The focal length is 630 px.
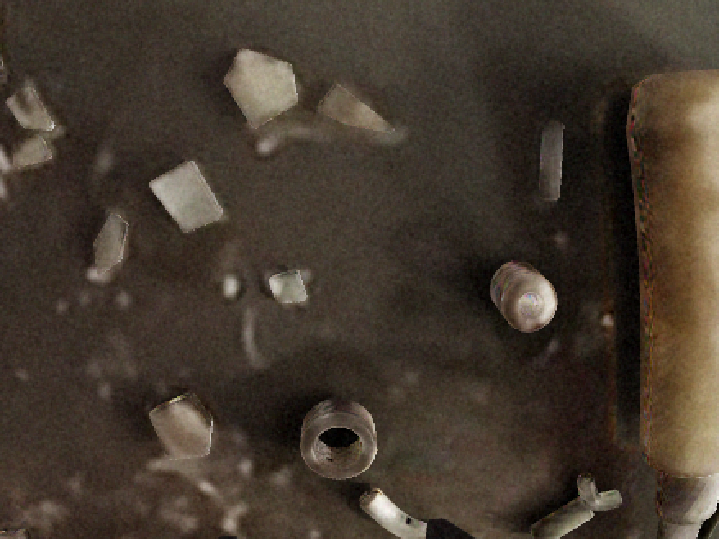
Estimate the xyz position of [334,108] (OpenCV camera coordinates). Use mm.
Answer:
(-5, -31, 117)

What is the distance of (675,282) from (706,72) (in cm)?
3.9

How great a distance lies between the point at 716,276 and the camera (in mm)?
103

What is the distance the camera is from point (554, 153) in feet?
0.391

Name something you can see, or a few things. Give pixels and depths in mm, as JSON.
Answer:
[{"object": "small forked cylinder", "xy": [556, 520], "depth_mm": 140}, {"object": "thin dark rod", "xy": [708, 526], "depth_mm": 148}, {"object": "metal collar", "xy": [334, 457], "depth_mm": 132}]

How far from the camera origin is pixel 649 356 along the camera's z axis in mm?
118

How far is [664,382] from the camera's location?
0.115m

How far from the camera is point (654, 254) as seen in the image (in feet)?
0.362

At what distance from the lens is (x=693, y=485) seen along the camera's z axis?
0.120m

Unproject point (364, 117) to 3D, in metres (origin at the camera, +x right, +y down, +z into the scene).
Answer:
(0.001, -0.029, 0.118)

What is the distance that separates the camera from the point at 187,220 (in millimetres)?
119

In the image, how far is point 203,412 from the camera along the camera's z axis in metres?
0.130
